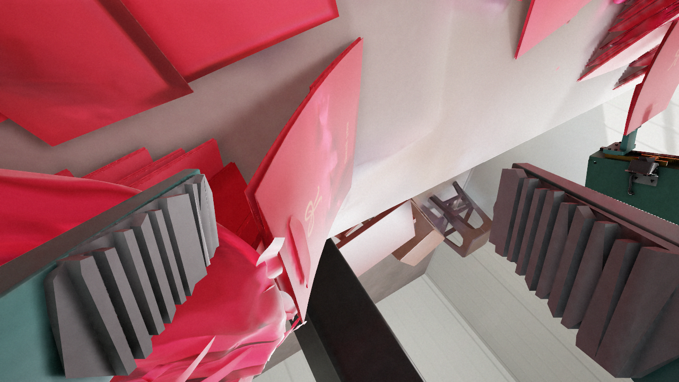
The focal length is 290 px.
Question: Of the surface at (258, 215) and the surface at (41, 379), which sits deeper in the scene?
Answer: I think the surface at (258, 215).

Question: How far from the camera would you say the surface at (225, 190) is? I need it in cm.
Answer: The camera is 19.8 cm from the surface at (225, 190).

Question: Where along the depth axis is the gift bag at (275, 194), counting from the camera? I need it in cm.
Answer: Close to 12.2 cm.

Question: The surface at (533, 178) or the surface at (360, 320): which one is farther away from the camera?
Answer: The surface at (360, 320) is further.

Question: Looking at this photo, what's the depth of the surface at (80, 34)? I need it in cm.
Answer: The depth is 9.7 cm.

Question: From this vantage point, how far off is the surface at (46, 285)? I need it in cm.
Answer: Somewhere near 3.8 cm.

